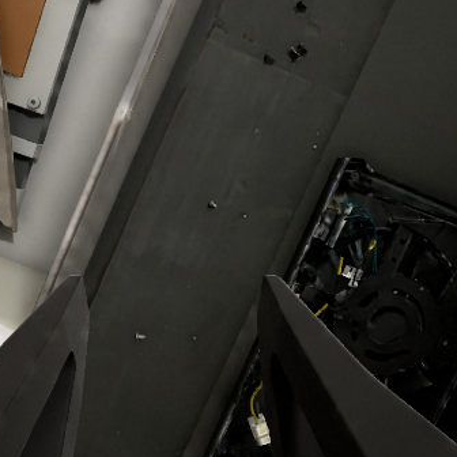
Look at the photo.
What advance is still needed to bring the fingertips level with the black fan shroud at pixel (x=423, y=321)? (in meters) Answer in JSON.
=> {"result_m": 0.078}
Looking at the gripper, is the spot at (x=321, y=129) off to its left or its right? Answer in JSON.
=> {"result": "right"}
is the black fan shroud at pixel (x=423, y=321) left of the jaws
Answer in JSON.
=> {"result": false}
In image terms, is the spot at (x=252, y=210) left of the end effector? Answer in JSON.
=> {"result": false}
